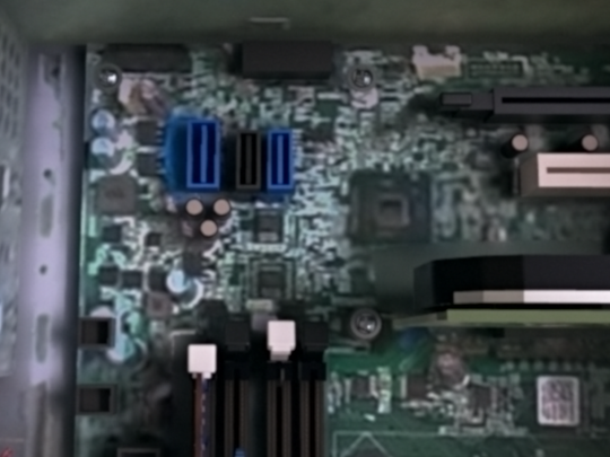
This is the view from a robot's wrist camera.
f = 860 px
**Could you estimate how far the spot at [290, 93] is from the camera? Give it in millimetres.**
249

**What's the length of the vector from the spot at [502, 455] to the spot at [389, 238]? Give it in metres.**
0.066

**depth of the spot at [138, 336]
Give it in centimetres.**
23.6

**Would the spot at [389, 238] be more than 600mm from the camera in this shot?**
No.

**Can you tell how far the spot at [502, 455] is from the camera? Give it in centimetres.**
23.9

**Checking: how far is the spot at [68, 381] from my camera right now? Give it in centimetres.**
24.2

